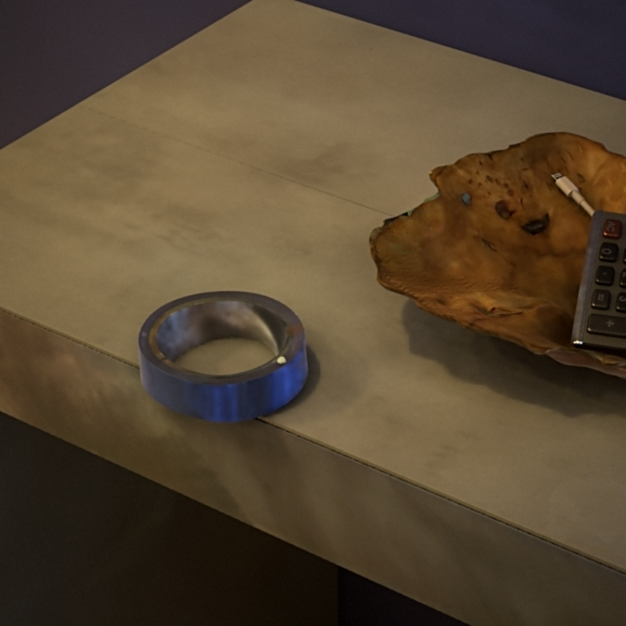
Relative to the white adapter at pixel [563, 180], pixel [52, 73] is further back by 1.7 ft.
Measured point to point, pixel [135, 132] and the blue ring at pixel [175, 338] are 0.9 ft apart.
The blue ring at pixel [175, 338] lies at roughly 4.1 ft from the camera.
The camera is separated from pixel [207, 375] by 3.9 ft.
